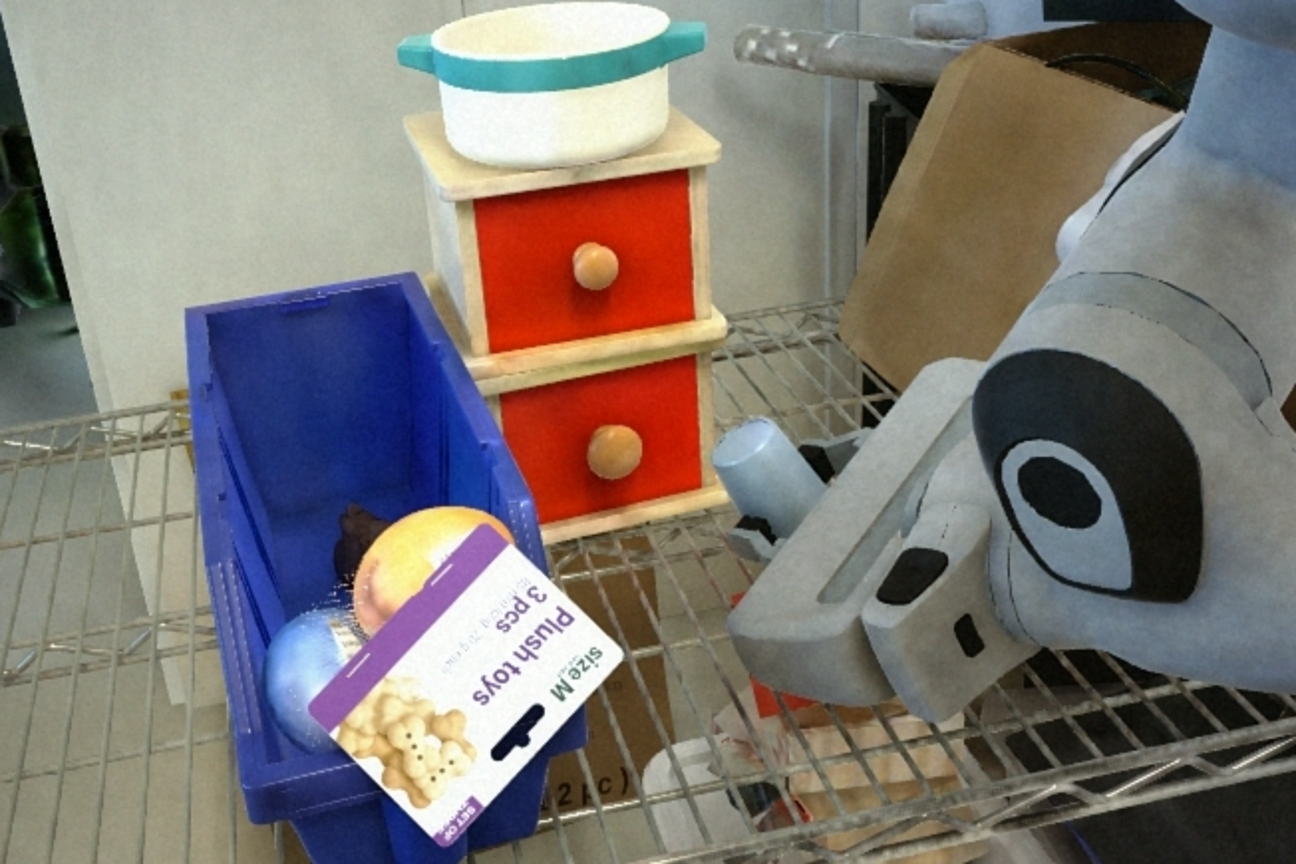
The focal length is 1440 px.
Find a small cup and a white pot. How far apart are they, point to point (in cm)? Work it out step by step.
Small cup: at (756, 443), depth ≈ 71.7 cm
White pot: at (519, 96), depth ≈ 71.2 cm
Difference in the image plane ≈ 20.9 cm
Depth difference = 71.7 − 71.2 = 0.5 cm
Total distance = √(difference in the image plane² + depth difference²) = √(20.9² + 0.5²) = 20.9 cm
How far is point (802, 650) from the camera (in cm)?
62.2
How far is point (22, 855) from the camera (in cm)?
166.5
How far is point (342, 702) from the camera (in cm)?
55.6
